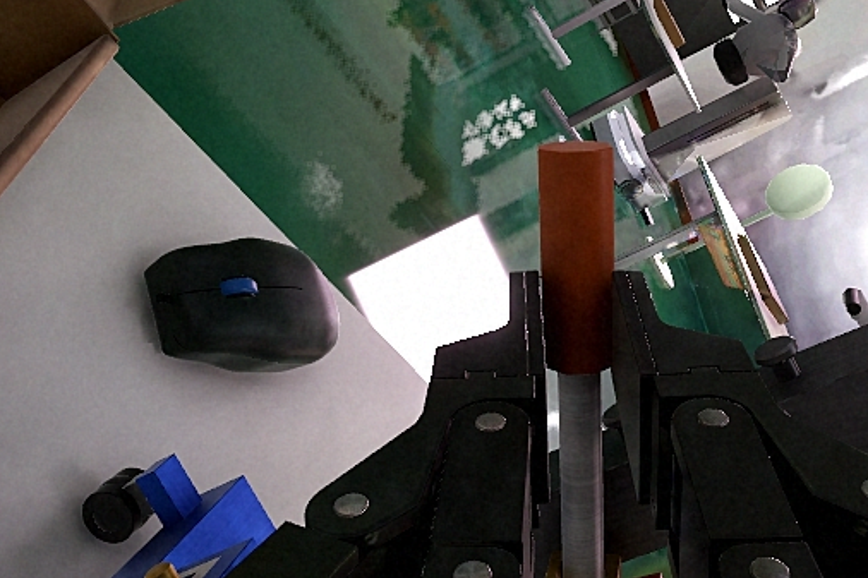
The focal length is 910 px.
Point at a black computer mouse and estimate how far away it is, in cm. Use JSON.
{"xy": [194, 304], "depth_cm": 35.4}
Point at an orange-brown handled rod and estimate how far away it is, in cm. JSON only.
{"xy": [573, 295], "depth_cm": 15.7}
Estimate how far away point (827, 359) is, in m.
0.18
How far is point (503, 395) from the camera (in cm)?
12.3
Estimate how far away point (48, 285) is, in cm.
32.0
